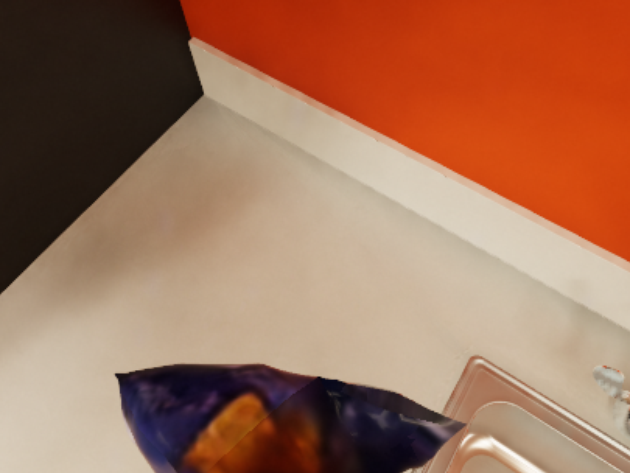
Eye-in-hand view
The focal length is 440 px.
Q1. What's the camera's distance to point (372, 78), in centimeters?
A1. about 47.1 centimeters

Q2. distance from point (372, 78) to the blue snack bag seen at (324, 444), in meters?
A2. about 0.405 meters

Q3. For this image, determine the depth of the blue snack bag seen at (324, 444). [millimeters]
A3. about 148 millimeters

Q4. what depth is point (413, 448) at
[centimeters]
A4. about 15.2 centimeters

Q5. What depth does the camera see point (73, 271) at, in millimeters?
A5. about 567 millimeters

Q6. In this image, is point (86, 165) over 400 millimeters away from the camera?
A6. yes

